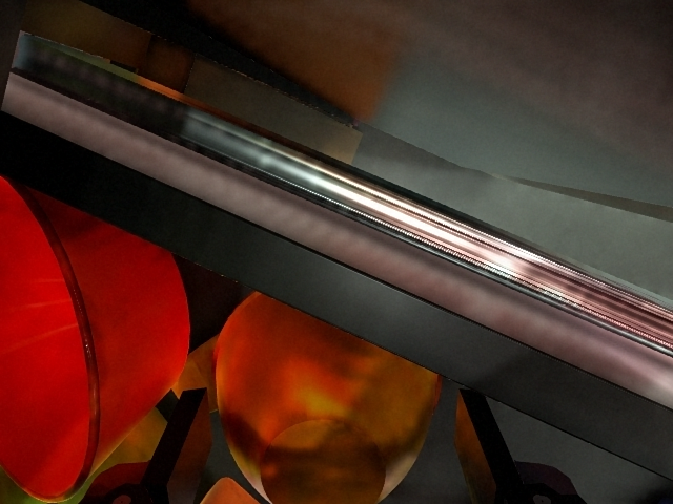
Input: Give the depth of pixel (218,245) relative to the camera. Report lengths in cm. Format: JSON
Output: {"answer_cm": 10.6}
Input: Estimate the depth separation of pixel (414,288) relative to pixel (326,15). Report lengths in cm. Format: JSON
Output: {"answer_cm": 3.2}
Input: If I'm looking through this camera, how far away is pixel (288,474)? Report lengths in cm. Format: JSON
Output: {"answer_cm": 12.5}
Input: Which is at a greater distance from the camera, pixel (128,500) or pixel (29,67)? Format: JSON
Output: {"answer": "pixel (29,67)"}
